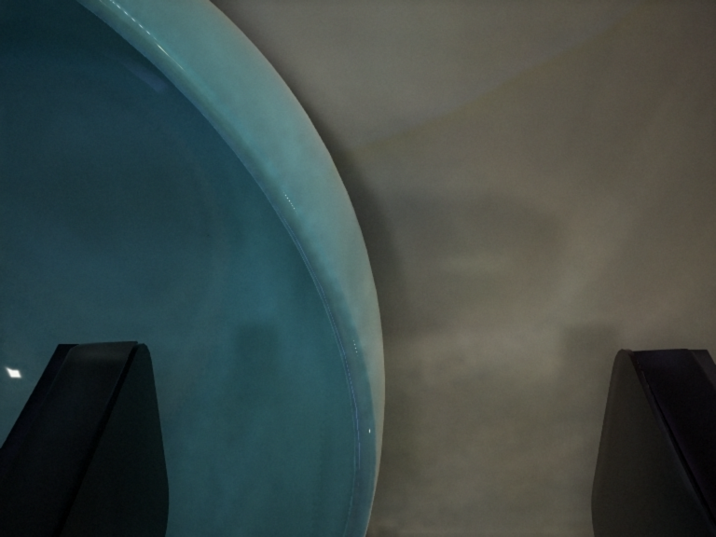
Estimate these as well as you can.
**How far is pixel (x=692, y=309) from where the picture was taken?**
11.5 centimetres

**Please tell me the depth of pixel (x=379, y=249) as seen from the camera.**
12.4 centimetres

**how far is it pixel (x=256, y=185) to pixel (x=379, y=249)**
2.1 centimetres

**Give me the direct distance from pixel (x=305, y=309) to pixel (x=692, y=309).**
5.3 centimetres

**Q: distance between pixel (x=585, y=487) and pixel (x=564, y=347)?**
2.1 centimetres

